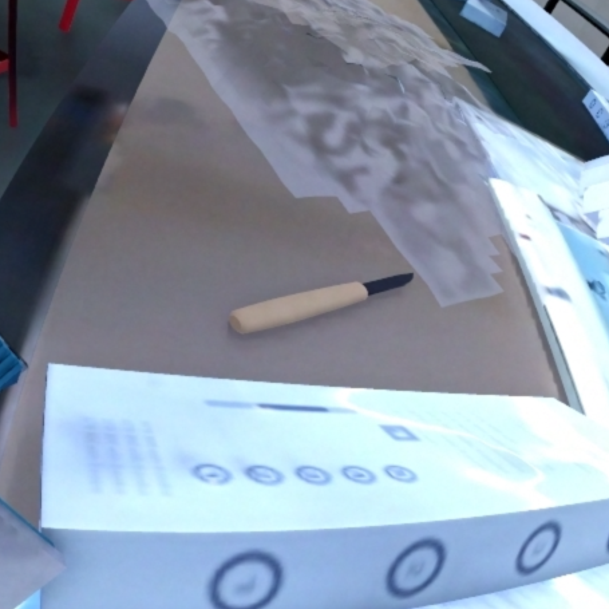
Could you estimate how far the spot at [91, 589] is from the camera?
about 105 mm
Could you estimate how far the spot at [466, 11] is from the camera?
about 1029 mm
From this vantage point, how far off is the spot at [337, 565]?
about 126 mm
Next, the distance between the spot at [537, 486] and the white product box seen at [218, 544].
about 100 mm
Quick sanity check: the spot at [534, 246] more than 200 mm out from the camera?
yes
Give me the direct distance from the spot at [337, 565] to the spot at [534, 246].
about 324 mm
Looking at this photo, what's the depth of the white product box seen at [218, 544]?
about 113 mm
